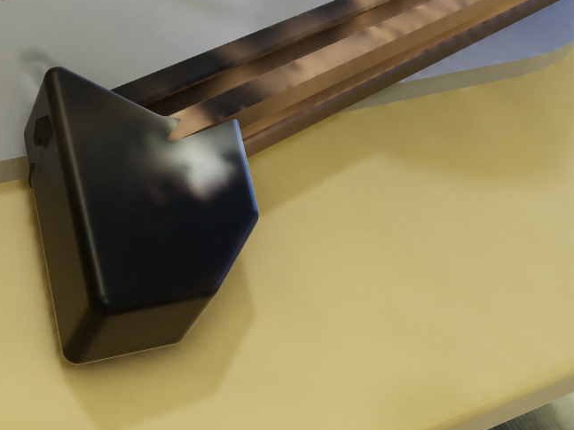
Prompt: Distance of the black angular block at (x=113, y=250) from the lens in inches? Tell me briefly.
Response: Maybe 8.9 inches.

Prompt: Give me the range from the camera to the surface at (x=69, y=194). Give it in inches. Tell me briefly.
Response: 9.1 inches.

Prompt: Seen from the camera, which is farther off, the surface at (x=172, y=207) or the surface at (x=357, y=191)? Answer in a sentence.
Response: The farther one is the surface at (x=357, y=191).

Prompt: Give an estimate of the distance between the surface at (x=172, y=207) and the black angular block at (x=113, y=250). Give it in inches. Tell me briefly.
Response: About 0.9 inches, straight-line.

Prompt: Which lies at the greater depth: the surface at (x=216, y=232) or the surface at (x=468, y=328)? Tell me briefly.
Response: The surface at (x=468, y=328), by depth.

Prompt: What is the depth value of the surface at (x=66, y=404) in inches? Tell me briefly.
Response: About 9.2 inches from the camera.

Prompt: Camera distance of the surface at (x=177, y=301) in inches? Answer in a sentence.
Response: The camera is 9.0 inches from the surface at (x=177, y=301).

